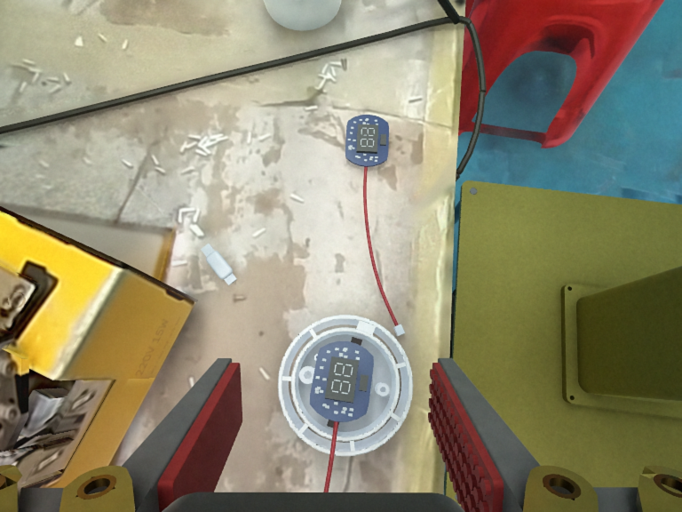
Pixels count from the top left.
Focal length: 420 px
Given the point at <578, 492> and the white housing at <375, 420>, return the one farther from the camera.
white housing at <375, 420>
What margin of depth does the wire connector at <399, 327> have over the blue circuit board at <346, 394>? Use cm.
3.8
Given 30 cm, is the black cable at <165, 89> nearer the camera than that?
Yes
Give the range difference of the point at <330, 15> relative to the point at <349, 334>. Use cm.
6.0
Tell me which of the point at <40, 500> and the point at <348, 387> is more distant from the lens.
point at <348, 387>
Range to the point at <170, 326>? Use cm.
18.2
